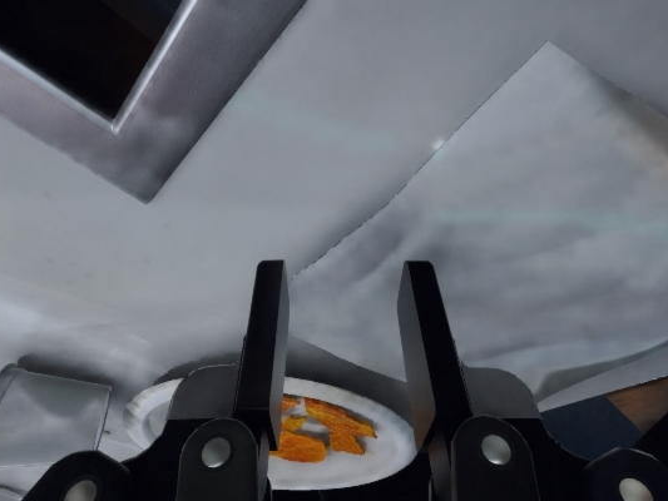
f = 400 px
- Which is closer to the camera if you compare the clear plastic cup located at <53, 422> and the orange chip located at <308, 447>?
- the clear plastic cup
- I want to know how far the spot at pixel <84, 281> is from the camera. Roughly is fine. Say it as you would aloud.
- six inches
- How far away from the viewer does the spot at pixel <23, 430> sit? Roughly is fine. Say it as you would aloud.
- seven inches
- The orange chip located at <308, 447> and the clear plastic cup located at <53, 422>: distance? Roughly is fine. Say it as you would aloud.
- five inches
